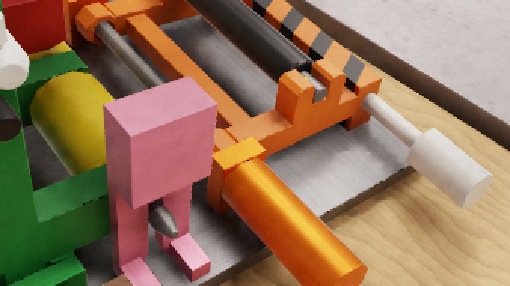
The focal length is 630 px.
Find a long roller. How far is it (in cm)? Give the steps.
Location: (252, 32)
Opposite edges: (235, 46), (260, 16)
Size in the image = √((260 − 235)² + (46 − 16)²) = 39 px
Real size ≈ 1.4 cm
Distance from the camera = focal length × real size ÷ size in the image = 630 × 1.4 ÷ 39 = 22.6 cm
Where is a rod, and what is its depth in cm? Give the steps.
Location: (285, 211)
Opposite edges: (271, 252), (313, 211)
Size in the image = √((313 − 271)² + (252 − 211)²) = 59 px
Real size ≈ 1.7 cm
Distance from the camera = focal length × real size ÷ size in the image = 630 × 1.7 ÷ 59 = 18.2 cm
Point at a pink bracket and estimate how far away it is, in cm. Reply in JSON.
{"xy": [150, 127], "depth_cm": 13.4}
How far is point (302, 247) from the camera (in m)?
0.17
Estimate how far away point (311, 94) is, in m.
0.21
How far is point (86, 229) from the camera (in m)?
0.16
